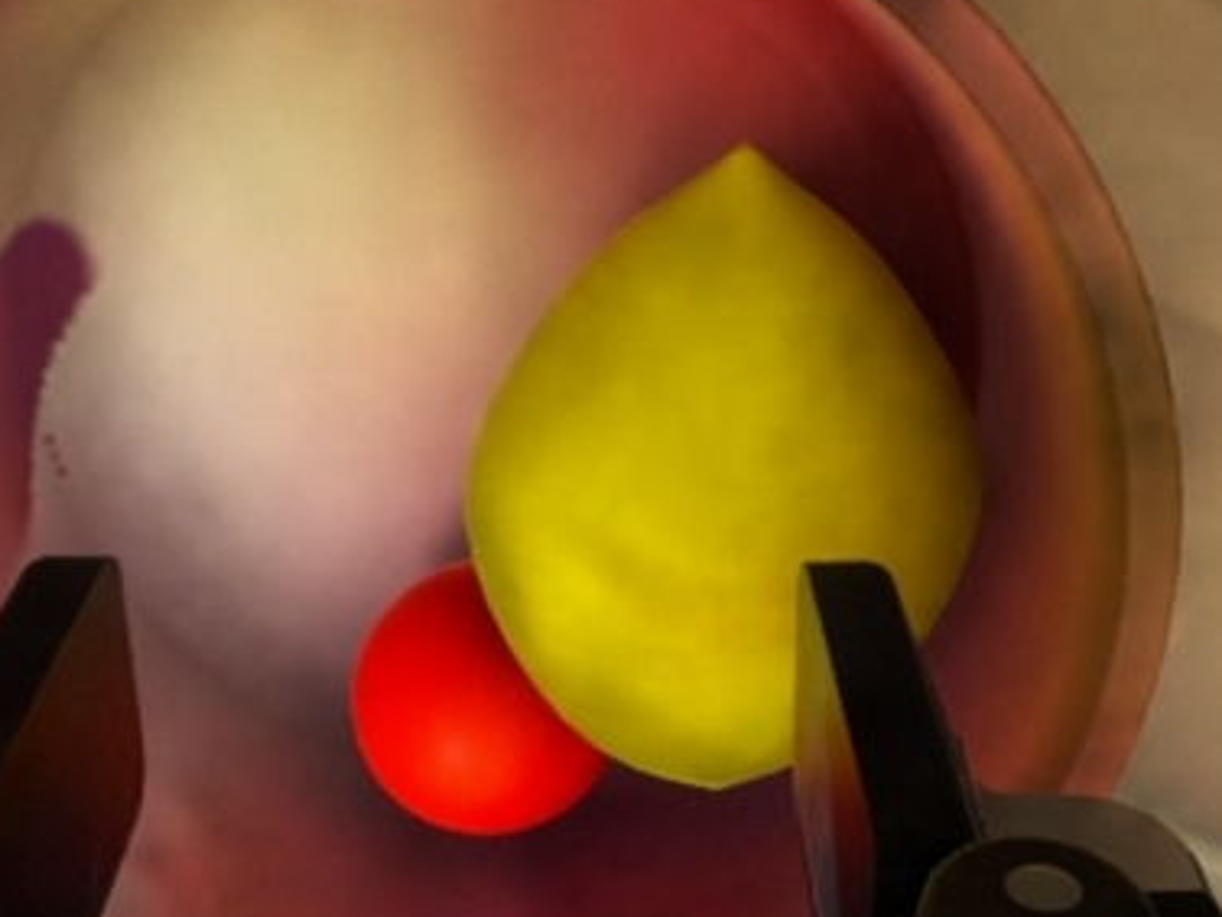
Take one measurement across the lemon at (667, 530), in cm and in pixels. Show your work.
Physical size ≈ 4.6 cm
Opposite edges: (521, 666), (912, 304)
Size in the image = √((912 − 521)² + (666 − 304)²) = 533 px
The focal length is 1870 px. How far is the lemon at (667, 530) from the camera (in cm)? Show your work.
Distance from the camera = focal length × physical size / size in the image = 1870 × 4.6 / 533 = 16.1 cm
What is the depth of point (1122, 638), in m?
0.14
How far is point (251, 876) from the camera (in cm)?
19.1
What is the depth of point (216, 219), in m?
0.19
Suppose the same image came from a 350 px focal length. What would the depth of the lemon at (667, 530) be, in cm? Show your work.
Distance from the camera = focal length × physical size / size in the image = 350 × 4.6 / 533 = 3.0 cm
